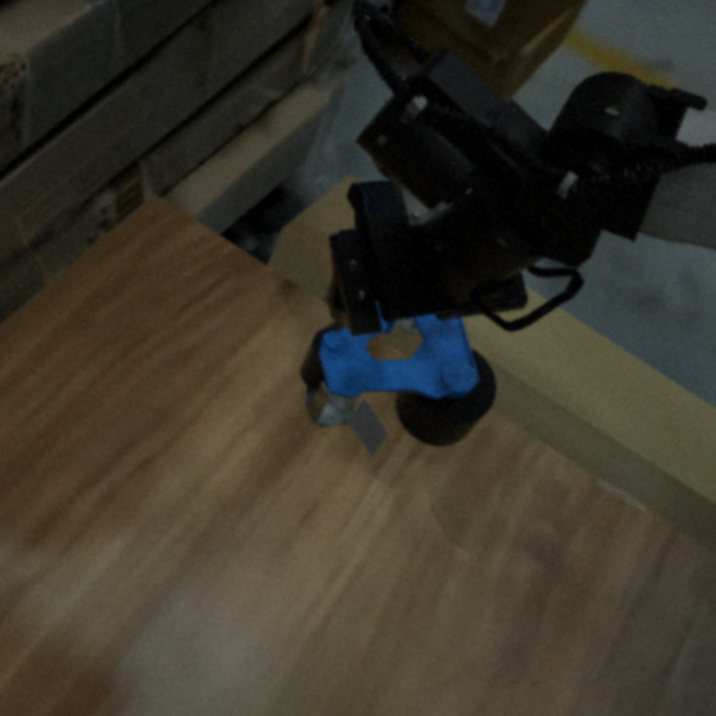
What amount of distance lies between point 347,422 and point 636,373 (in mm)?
334

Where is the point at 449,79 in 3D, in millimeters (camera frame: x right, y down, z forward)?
(50, -151, 618)

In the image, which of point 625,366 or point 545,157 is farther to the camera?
point 625,366

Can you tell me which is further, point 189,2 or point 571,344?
point 189,2

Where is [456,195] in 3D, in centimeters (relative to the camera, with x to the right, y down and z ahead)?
(5.6, -9.2, 64.4)

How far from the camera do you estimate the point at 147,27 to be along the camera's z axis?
4.242ft

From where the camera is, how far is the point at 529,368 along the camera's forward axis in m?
1.041

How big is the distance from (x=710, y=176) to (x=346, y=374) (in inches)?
14.01

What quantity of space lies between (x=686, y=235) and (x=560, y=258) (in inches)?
3.16

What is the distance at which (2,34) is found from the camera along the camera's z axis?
1102mm

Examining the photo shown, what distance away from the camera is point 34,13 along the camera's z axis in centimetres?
112.8

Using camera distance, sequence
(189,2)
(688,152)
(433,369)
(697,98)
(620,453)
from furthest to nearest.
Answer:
(189,2) → (620,453) → (433,369) → (697,98) → (688,152)

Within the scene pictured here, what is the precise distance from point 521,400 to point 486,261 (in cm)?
40.2

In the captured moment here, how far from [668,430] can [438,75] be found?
549 millimetres

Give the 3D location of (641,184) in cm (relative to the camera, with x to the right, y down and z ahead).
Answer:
(14.5, -8.9, 58.1)

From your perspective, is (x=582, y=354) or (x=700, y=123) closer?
(x=700, y=123)

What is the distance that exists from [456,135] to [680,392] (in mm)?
556

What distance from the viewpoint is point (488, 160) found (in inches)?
24.78

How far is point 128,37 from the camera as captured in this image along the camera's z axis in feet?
4.151

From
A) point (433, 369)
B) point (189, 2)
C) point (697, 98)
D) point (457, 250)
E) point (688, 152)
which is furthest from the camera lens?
point (189, 2)

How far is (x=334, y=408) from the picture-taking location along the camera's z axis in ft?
2.971

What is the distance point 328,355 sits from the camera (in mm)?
857

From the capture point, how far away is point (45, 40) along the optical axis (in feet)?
3.671
